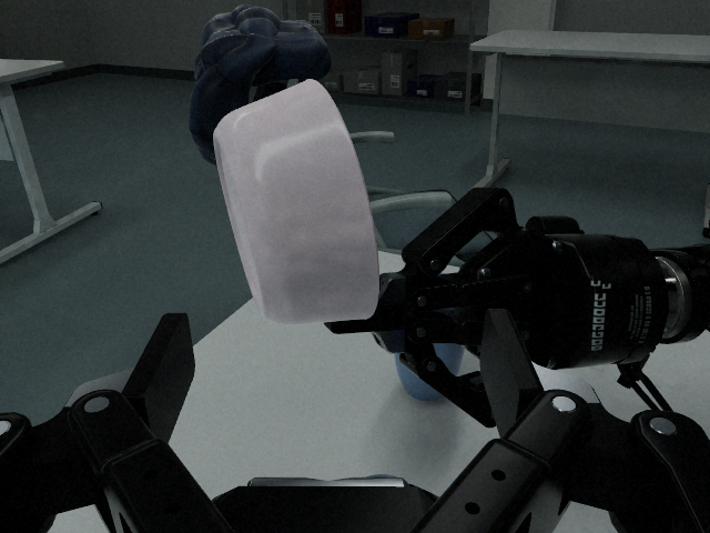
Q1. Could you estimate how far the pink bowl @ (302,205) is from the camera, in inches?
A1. 8.9 in.

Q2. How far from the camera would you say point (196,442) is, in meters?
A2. 0.529 m.

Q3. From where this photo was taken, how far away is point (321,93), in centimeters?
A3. 24.4 cm.

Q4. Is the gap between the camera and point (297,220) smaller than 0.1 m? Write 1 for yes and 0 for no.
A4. 0

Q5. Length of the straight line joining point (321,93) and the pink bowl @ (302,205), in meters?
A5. 0.052 m.

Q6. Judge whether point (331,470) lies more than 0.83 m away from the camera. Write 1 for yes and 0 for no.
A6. 0

